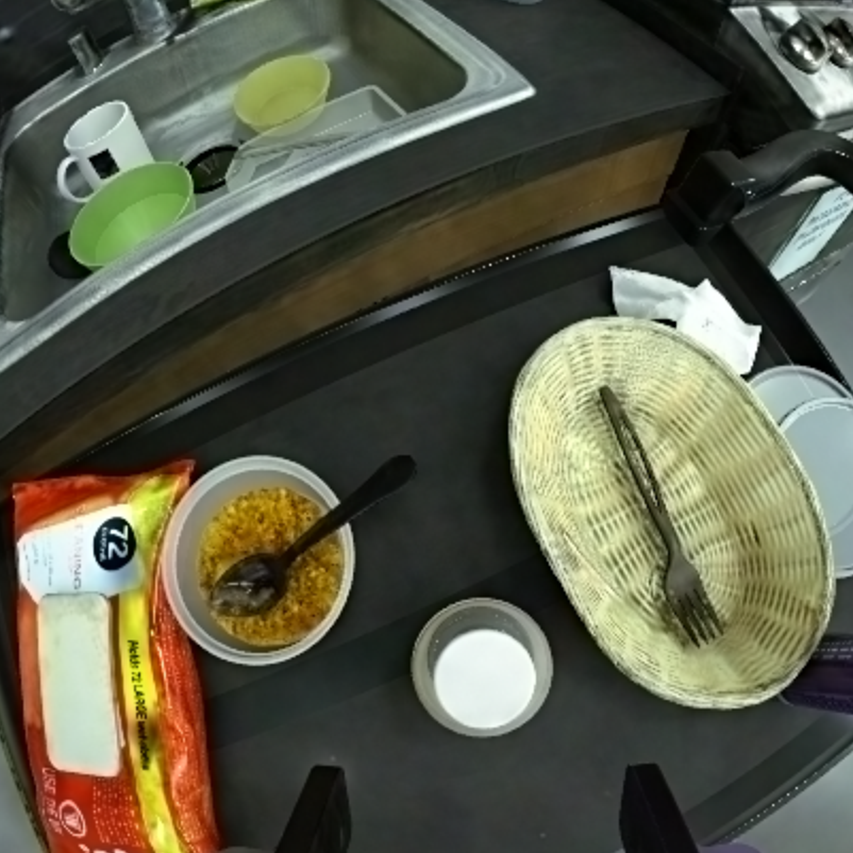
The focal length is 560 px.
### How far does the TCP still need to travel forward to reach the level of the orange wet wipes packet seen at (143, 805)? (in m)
0.106 m in the pointing direction.

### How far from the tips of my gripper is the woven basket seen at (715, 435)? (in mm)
Approximately 272 mm.

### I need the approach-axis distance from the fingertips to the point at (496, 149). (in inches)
11.9 in forward.

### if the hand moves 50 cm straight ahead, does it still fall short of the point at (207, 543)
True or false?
false

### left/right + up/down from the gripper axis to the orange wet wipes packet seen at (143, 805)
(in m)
Go 0.190 m left and 0.132 m down.

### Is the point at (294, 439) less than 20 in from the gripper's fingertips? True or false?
true

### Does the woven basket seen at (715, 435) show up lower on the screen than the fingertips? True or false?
False.

